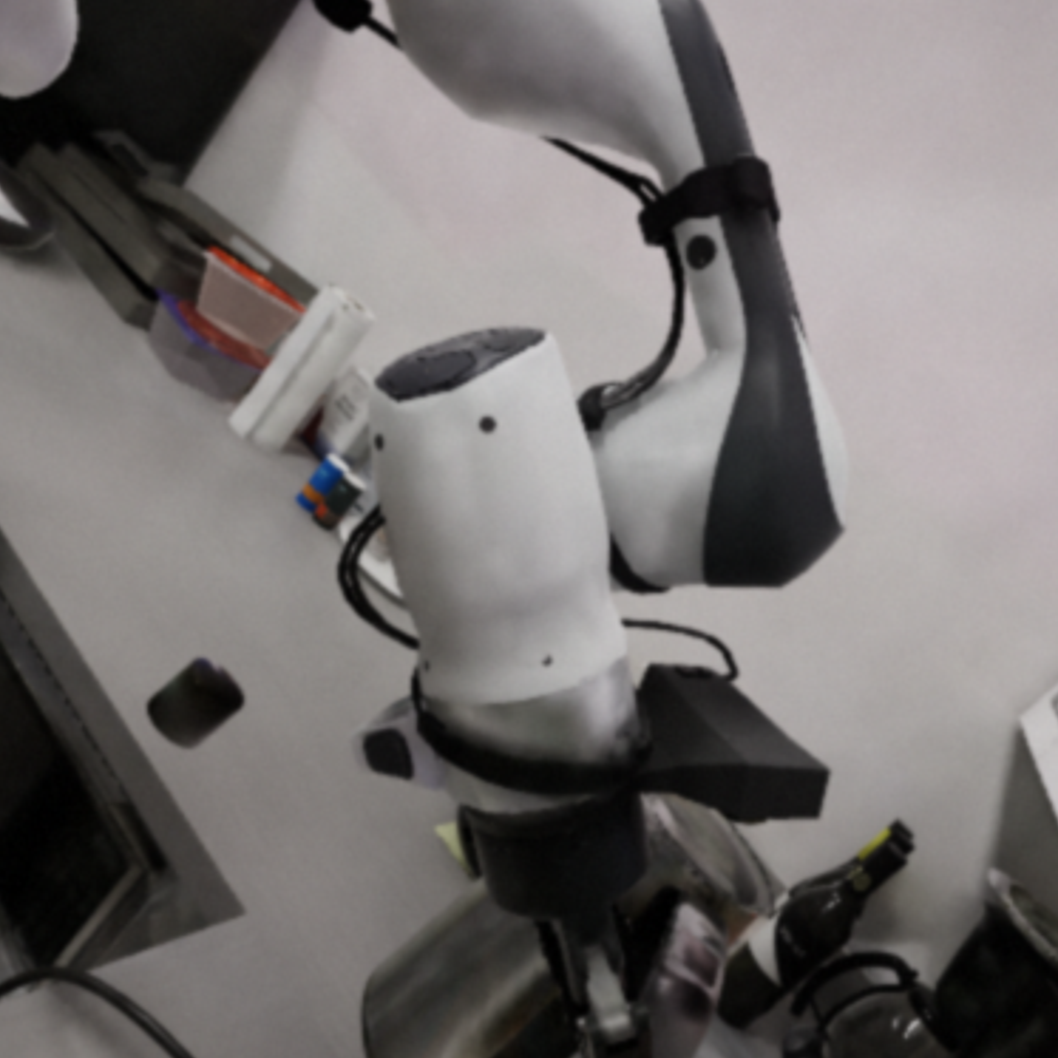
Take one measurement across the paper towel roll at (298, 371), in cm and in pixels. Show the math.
True size ≈ 28.6 cm
Edge pixels: (248, 439), (354, 298)
Apparent size = √((354 − 248)² + (439 − 298)²) = 176 px
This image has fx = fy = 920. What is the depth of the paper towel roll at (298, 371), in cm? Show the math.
Depth = focal length × true size ÷ apparent size = 920 × 28.6 ÷ 176 = 149.5 cm
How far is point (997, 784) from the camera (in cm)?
121.4
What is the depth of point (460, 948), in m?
0.529
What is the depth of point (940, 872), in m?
1.237
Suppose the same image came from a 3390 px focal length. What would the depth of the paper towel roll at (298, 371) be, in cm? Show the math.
Depth = focal length × true size ÷ apparent size = 3390 × 28.6 ÷ 176 = 550.9 cm
